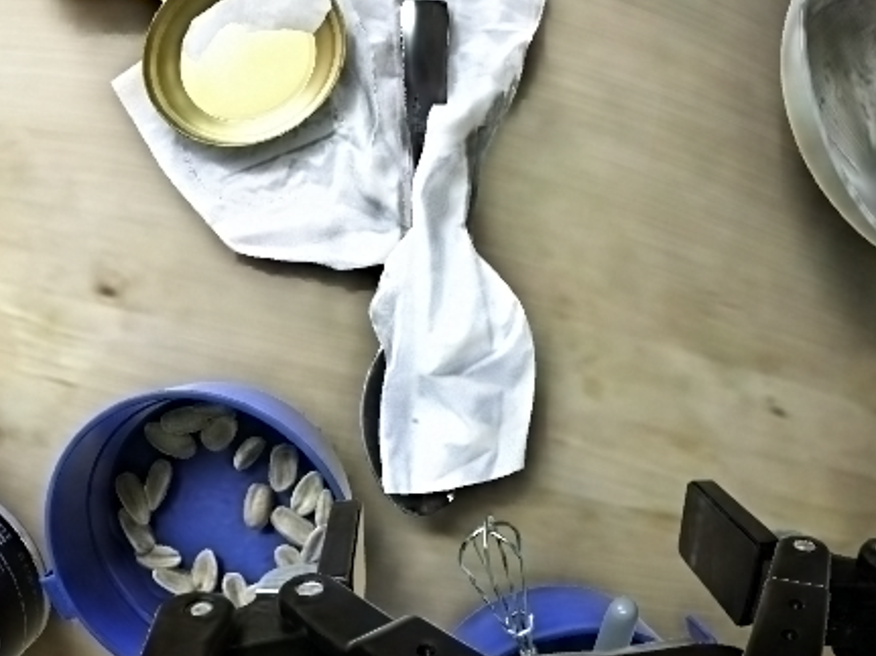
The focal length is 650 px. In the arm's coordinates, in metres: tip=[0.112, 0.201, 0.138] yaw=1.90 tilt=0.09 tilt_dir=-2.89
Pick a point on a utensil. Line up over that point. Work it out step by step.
Utensil: pixel (415, 35)
Spot straight below the gripper: (488, 456)
Error right in the image ≈ -0.020 m
Error up in the image ≈ 0.148 m
Image right, in the arm's axes = (cos(yaw), sin(yaw)) = (cos(1.90), sin(1.90)) = (-0.323, 0.946)
Image up, in the arm's axes = (-sin(yaw), cos(yaw)) = (-0.946, -0.323)
Move = error right * image right + error up * image up = -0.020 * (-0.323, 0.946) + 0.148 * (-0.946, -0.323) = (-0.134, -0.067) m
New position = tip + move = (0.112, 0.201) + (-0.134, -0.067) = (-0.022, 0.134) m
Length of the move = sqrt((-0.134)^2 + (-0.067)^2) = 0.150 m
Lined up before the move (within 0.02 m)? 0.150 >= 0.02, so no
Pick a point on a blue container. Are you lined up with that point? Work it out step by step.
Blue container: pixel (120, 587)
Spot straight below the gripper: (488, 456)
Error right in the image ≈ -0.139 m
Error up in the image ≈ -0.050 m
Image right, in the arm's axes = (cos(yaw), sin(yaw)) = (cos(1.90), sin(1.90)) = (-0.323, 0.946)
Image up, in the arm's axes = (-sin(yaw), cos(yaw)) = (-0.946, -0.323)
Move = error right * image right + error up * image up = -0.139 * (-0.323, 0.946) + (-0.050) * (-0.946, -0.323) = (0.092, -0.115) m
New position = tip + move = (0.112, 0.201) + (0.092, -0.115) = (0.204, 0.086) m
Length of the move = sqrt(0.092^2 + (-0.115)^2) = 0.147 m
Lined up (within 0.02 m)? 0.147 >= 0.02, so no
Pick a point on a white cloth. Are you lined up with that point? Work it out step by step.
White cloth: pixel (348, 222)
Spot straight below the gripper: (488, 456)
Error right in the image ≈ -0.045 m
Error up in the image ≈ 0.081 m
Image right, in the arm's axes = (cos(yaw), sin(yaw)) = (cos(1.90), sin(1.90)) = (-0.323, 0.946)
Image up, in the arm's axes = (-sin(yaw), cos(yaw)) = (-0.946, -0.323)
Move = error right * image right + error up * image up = -0.045 * (-0.323, 0.946) + 0.081 * (-0.946, -0.323) = (-0.062, -0.069) m
New position = tip + move = (0.112, 0.201) + (-0.062, -0.069) = (0.050, 0.132) m
Length of the move = sqrt((-0.062)^2 + (-0.069)^2) = 0.093 m
Lined up (within 0.02 m)? 0.093 >= 0.02, so no
